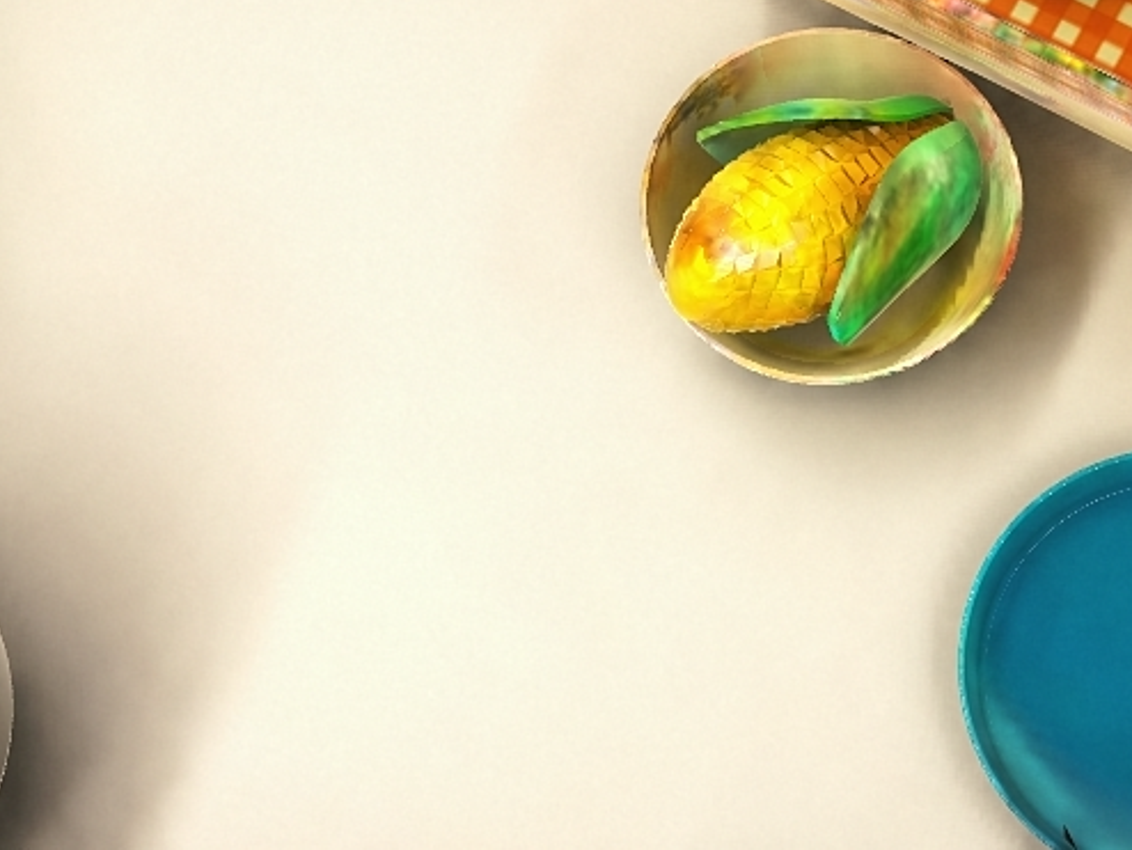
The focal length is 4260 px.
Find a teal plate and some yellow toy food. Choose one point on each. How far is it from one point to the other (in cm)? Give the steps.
Teal plate: at (1096, 651), depth ≈ 93.1 cm
Yellow toy food: at (794, 184), depth ≈ 91.1 cm
Offset across the image ≈ 12.1 cm
Depth offset = 93.1 − 91.1 = 2.0 cm
Distance = √(offset across the image² + depth offset²) = √(12.1² + 2.0²) = 12.3 cm
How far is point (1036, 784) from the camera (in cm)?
92.2
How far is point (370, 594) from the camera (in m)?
0.937
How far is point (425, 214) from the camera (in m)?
0.964
